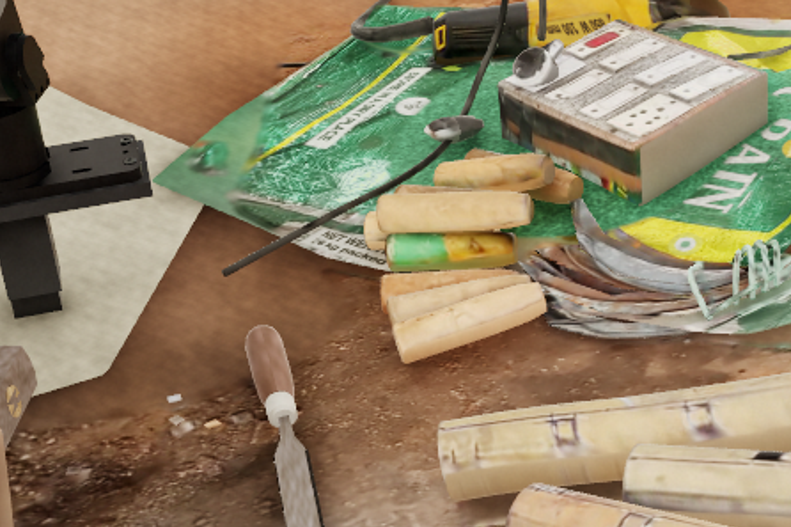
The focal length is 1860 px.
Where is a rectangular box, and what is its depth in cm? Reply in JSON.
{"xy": [680, 110], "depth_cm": 152.3}
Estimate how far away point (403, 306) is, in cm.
140.1
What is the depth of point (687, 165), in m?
1.535
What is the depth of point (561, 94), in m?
1.583
